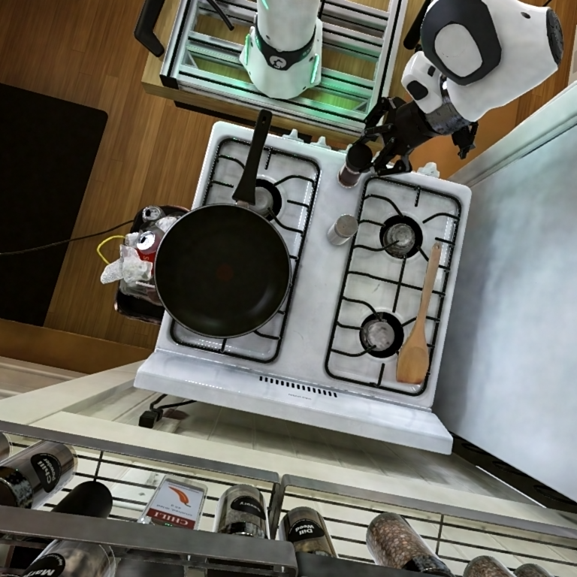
Q1. Work out how far the stove grate near [270, 150] is from the camera's viewpoint. No need to be exact.
A1. 34 in.

Q2. Work out how far the wooden spatula near [410, 354] is from the stove grate near [270, 150]. No need to be exact.
A2. 21 in.

Q3. Please give distance of the used tissue near [121, 268] from the frying pan near [217, 291]. No need to be exact.
A3. 14 in.

Q4. How far off is the spot at [86, 502] from whoever took this picture? No need to be exact.
A4. 12 in.

Q5. If you stretched a string from the spot at [530, 51] straight to the spot at [86, 523], how long would it be? No need to be exact.
A5. 25 in.

Q6. the camera and the wooden spatula near [410, 354] less than 40 in apart? Yes or no?
A6. Yes.

